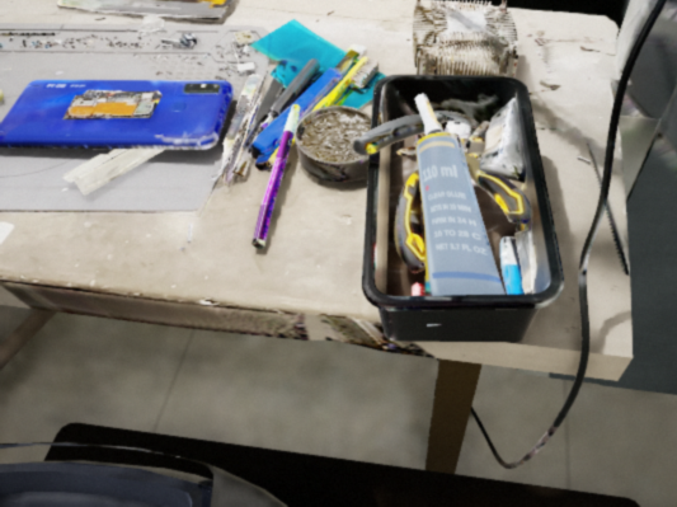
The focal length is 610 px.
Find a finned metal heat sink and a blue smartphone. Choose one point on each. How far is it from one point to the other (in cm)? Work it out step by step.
Finned metal heat sink: pixel (441, 27), depth ≈ 49.1 cm
Blue smartphone: pixel (187, 126), depth ≈ 44.7 cm
Difference across the image ≈ 20.7 cm
Depth difference = 49.1 - 44.7 = 4.4 cm
Straight-line distance = √(difference across the image² + depth difference²) = √(20.7² + 4.4²) = 21.2 cm
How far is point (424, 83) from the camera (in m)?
0.433
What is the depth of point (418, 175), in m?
0.380
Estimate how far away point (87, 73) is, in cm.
51.3
